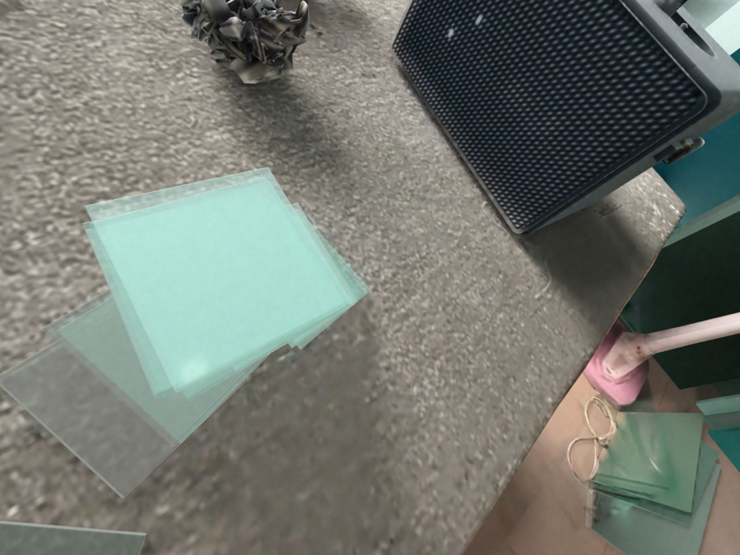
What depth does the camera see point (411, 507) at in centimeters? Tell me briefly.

Somewhere near 17.3cm.

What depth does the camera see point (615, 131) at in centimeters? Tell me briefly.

Somewhere near 21.7cm.

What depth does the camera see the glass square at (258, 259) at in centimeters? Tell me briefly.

Somewhere near 13.0cm.

